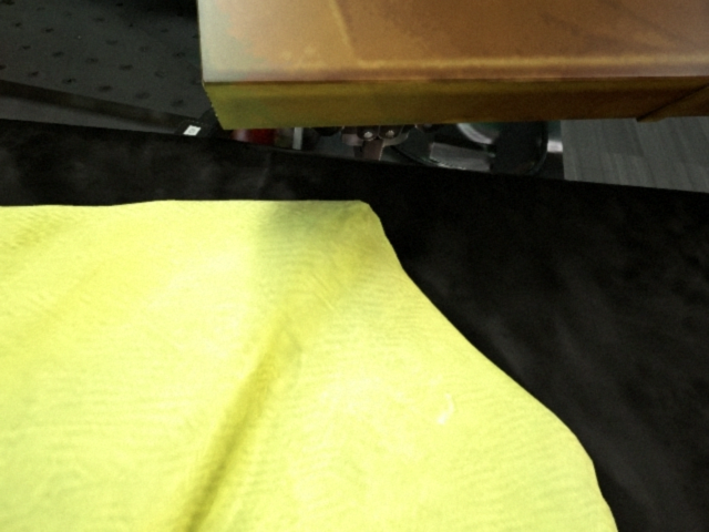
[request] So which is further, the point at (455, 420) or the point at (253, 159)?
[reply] The point at (253, 159)
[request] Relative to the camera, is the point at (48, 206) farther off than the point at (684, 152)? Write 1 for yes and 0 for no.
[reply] 0
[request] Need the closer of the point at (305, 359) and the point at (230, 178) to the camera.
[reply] The point at (305, 359)
